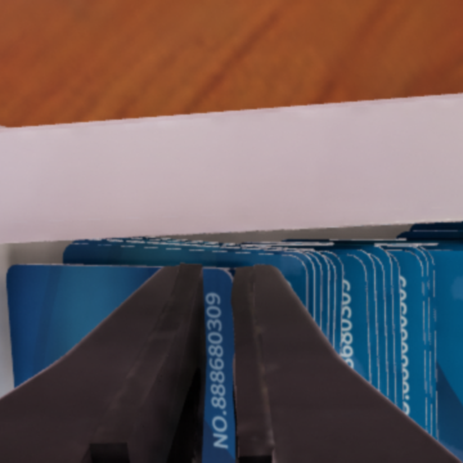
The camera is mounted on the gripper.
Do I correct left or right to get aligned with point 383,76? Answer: right
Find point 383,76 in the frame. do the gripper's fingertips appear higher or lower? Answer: lower
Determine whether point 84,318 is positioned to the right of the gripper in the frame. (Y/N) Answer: N
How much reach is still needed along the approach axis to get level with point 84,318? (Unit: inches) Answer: ~0.9 in
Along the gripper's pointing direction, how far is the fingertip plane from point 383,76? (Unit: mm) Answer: ~51 mm
